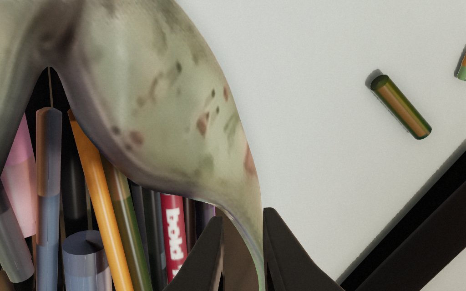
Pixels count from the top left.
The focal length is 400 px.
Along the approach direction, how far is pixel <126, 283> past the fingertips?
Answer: 2.7 centimeters
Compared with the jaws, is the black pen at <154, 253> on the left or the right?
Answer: left
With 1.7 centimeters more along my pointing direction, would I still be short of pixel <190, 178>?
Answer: yes
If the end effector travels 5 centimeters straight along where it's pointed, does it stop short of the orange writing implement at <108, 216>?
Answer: no
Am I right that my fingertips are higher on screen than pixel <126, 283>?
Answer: yes
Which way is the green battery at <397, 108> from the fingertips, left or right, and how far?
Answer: 8.1 centimeters right
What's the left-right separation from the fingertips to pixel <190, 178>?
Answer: 1.9 centimeters left
